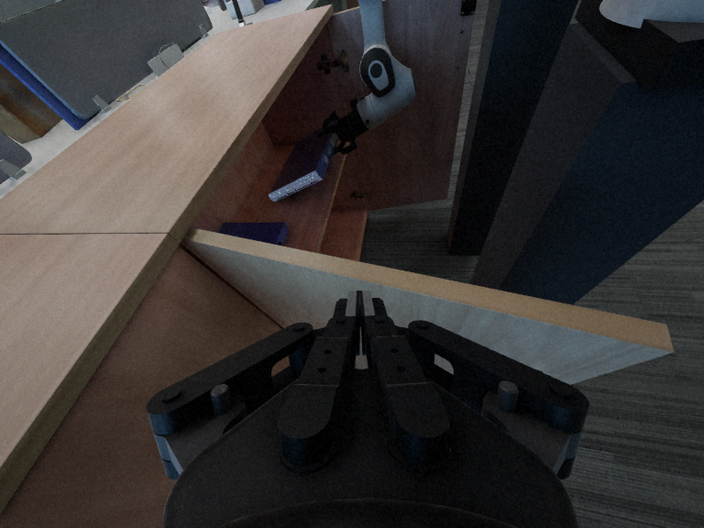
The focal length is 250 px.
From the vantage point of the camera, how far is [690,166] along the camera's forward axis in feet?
0.779

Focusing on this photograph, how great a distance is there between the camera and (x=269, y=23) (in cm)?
77.3

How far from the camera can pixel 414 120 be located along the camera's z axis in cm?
101.4

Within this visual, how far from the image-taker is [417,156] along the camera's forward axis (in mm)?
1144

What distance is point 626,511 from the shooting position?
0.671 meters

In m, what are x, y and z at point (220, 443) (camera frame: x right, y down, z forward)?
(-0.032, 0.043, 0.060)

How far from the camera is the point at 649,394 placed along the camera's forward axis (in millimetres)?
791

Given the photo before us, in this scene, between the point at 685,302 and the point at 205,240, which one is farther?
the point at 685,302

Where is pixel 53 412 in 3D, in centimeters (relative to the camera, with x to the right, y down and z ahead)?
(-22.9, 11.4, 19.1)

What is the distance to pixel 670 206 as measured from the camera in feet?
0.904

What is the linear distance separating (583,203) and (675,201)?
0.083 meters

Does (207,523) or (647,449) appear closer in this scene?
(207,523)

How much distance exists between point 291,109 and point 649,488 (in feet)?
5.474

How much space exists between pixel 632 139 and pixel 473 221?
0.817 meters

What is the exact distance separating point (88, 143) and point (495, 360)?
2.441 ft

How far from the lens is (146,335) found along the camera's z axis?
0.260 m
